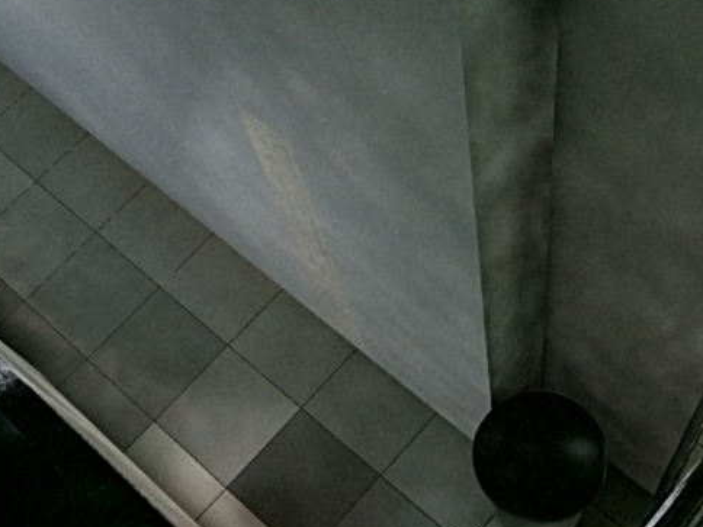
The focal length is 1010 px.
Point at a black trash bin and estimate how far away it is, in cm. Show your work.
Pixel: (551, 460)
Opposite edges: (472, 457), (608, 457)
Size in pixels = 608 - 472 = 136 px
Real size ≈ 29.7 cm
Depth = focal length * real size / size in pixels = 1010 * 29.7 / 136 = 220.6 cm
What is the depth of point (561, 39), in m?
1.336
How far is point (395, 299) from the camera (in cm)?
217.5
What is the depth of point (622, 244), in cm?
165.7
